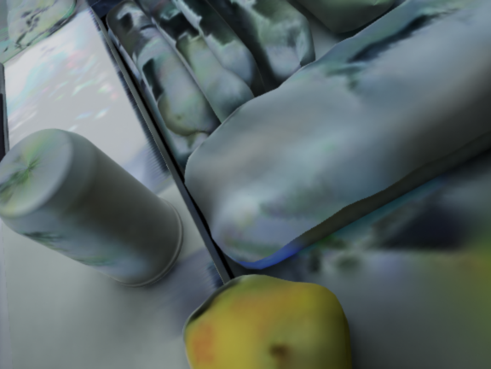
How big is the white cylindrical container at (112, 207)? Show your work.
Physical span ≈ 17.3 cm
Edge pixels: (1, 160), (180, 250)
Span in pixels = √((180 - 1)² + (250 - 160)²) = 200 px
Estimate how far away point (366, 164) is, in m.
0.316
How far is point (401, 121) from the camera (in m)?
0.308
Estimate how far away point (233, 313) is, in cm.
26.1
